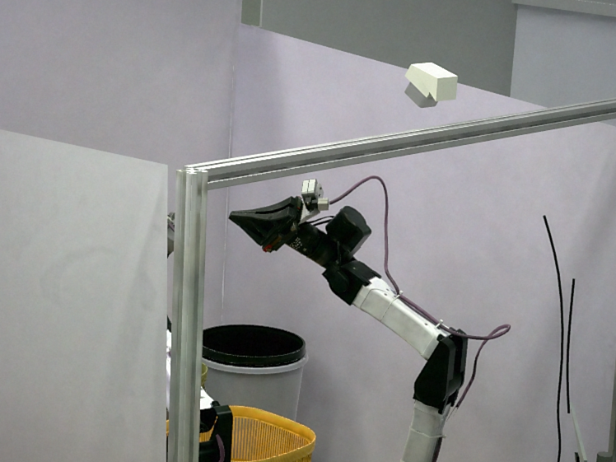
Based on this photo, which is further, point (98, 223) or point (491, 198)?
point (491, 198)

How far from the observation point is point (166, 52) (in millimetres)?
3522

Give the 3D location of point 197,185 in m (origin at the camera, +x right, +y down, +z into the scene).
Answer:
(-0.140, -0.057, 2.132)

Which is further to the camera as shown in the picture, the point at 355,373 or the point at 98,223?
the point at 355,373

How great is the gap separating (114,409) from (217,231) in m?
1.512

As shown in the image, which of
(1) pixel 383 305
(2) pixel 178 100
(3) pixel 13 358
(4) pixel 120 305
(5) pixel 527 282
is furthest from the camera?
(2) pixel 178 100

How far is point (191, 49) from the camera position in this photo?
140.78 inches

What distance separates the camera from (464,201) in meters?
3.361

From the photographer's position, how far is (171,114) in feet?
11.715

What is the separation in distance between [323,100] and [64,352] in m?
1.364

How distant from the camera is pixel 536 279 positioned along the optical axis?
128.73 inches

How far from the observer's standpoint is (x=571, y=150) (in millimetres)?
3169

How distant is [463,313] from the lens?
3419 mm

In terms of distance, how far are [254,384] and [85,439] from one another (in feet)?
3.785

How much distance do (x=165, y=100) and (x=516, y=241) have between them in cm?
81.0

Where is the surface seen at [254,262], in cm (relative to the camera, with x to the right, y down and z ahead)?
(-11.8, 7.0, 374.5)

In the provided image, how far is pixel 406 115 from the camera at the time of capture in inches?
134.39
